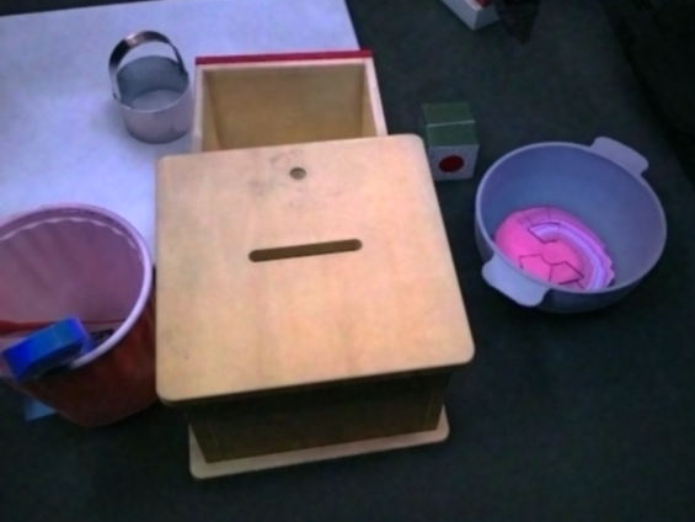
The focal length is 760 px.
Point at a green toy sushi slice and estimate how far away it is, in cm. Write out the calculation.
Position in the image: (434, 113)
Edge pixels: (418, 123), (470, 108)
Size in pixels = √((470 − 418)² + (123 − 108)²) = 54 px
True size ≈ 4.0 cm
Depth = focal length × true size ÷ size in pixels = 760 × 4.0 ÷ 54 = 56.3 cm
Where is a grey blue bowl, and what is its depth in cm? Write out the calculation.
Position in the image: (634, 211)
Edge pixels: (476, 235), (665, 216)
Size in pixels = √((665 − 476)² + (235 − 216)²) = 190 px
True size ≈ 12.4 cm
Depth = focal length × true size ÷ size in pixels = 760 × 12.4 ÷ 190 = 49.6 cm
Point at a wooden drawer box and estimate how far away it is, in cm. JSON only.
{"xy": [356, 356], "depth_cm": 36.1}
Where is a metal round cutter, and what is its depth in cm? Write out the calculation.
Position in the image: (170, 70)
Edge pixels: (137, 32), (165, 143)
Size in pixels = √((165 − 137)² + (143 − 32)²) = 114 px
True size ≈ 8.1 cm
Depth = focal length × true size ÷ size in pixels = 760 × 8.1 ÷ 114 = 54.0 cm
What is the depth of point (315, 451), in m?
0.439
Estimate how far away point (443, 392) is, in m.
0.404
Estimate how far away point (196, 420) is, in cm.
38.0
